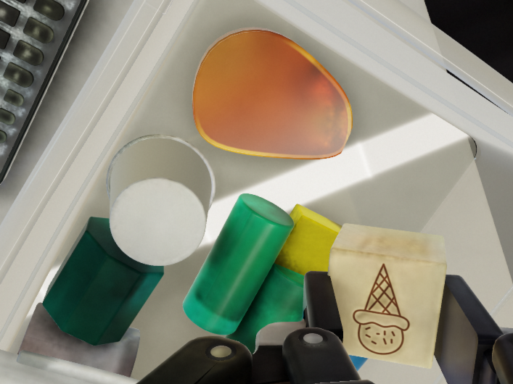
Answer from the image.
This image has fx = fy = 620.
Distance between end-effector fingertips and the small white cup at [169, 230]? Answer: My estimate: 4.1 inches.
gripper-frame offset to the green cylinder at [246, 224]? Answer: The TCP reaches the green cylinder at [246, 224] after a tool-frame translation of 1.6 inches left, 0.5 inches down and 4.1 inches forward.
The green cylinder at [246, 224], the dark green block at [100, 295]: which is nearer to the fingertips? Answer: It would be the green cylinder.
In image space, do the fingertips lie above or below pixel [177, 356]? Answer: In the camera image, the fingertips are above pixel [177, 356].
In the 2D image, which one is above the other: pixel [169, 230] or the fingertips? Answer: In the 2D image, pixel [169, 230] is above the fingertips.
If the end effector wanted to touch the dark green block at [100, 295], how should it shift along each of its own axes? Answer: Go 4.1 inches left, 1.5 inches down and 3.3 inches forward.
